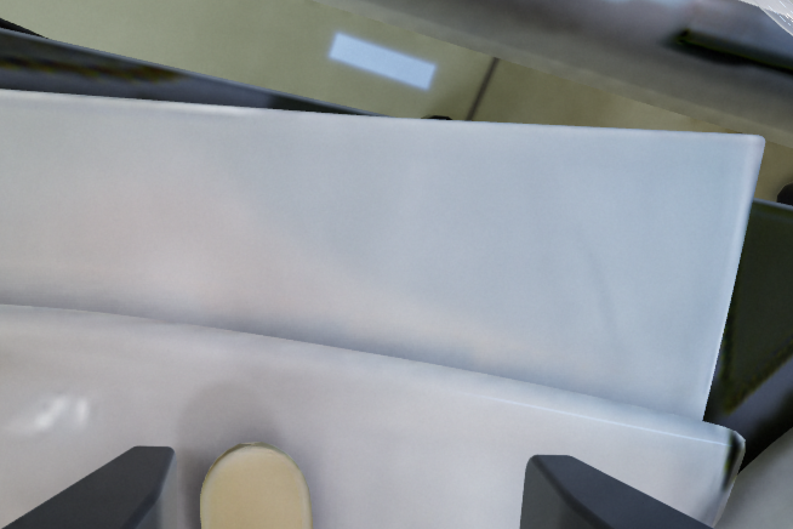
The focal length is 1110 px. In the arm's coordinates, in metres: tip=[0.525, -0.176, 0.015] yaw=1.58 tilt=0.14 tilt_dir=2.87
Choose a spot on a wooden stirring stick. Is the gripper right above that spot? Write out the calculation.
Wooden stirring stick: at (246, 489)
Where the gripper would land: (319, 396)
Error right in the image ≈ -0.009 m
Error up in the image ≈ -0.008 m
Image right, in the arm's axes = (cos(yaw), sin(yaw)) = (cos(1.58), sin(1.58)) = (-0.009, 1.000)
Image up, in the arm's axes = (-sin(yaw), cos(yaw)) = (-1.000, -0.009)
Move = error right · image right + error up · image up = -0.009 · (-0.009, 1.000) + (-0.008) · (-1.000, -0.009) = (0.008, -0.009) m
Target = tip + move = (0.525, -0.176) + (0.008, -0.009) = (0.533, -0.185) m
Distance to move = √(0.008² + (-0.009)²) = 0.012 m
Lined up (within 0.02 m)? 0.012 < 0.02, so yes
